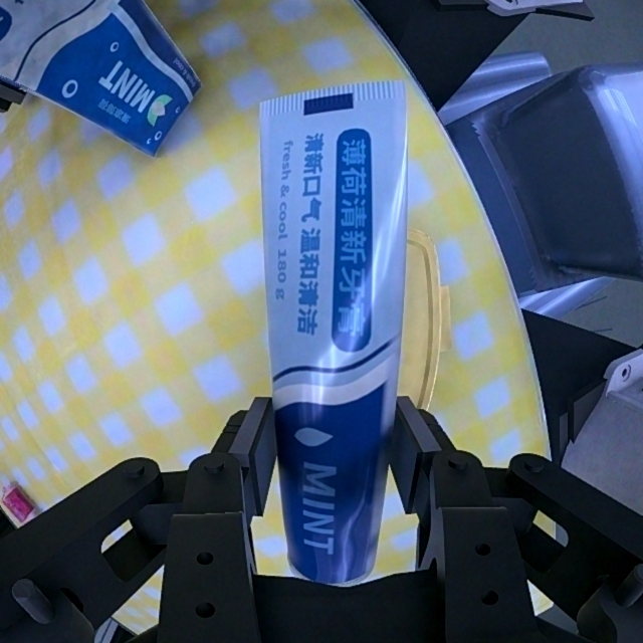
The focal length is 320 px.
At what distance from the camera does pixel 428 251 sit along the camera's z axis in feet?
0.41

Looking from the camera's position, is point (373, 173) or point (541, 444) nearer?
point (373, 173)

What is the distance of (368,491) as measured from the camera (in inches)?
3.44

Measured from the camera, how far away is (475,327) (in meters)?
0.20

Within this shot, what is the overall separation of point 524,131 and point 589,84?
10.5cm

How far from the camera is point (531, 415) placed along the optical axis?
0.702 feet

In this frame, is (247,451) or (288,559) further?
(288,559)

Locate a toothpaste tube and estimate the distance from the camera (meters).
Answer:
(340, 256), 0.084 meters

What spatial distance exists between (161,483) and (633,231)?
1.127 ft

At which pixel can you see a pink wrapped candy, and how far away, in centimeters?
(12, 498), 21.4 centimeters

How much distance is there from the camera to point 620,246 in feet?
0.65

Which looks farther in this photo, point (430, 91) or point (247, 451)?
point (430, 91)

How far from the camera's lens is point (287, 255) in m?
0.09

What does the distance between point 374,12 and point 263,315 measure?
0.32 m

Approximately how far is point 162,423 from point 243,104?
0.747ft

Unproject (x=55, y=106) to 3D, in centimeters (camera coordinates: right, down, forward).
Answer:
(-21.9, -17.7, 15.8)

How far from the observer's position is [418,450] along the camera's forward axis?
0.238ft

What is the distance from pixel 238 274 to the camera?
7.49 inches

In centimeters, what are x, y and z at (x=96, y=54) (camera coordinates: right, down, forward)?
(-9.4, -11.1, 7.7)
